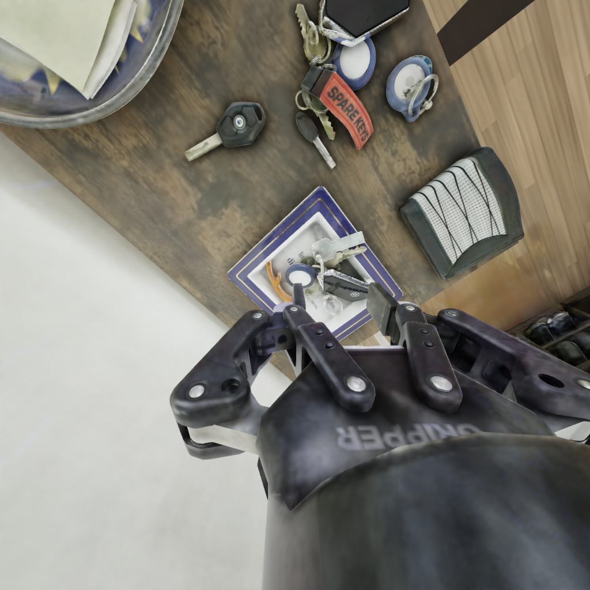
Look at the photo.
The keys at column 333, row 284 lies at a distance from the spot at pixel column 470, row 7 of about 744 millimeters.
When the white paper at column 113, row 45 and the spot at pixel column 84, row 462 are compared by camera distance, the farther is the white paper at column 113, row 45.
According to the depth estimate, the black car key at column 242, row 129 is 207 millimeters from the camera.
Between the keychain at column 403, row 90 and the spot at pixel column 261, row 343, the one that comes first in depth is the spot at pixel column 261, row 343.
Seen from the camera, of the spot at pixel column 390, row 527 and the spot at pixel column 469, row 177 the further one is the spot at pixel column 469, row 177.
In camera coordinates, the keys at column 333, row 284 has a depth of 253 millimeters.
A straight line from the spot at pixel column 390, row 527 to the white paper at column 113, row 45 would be 314 millimeters long.
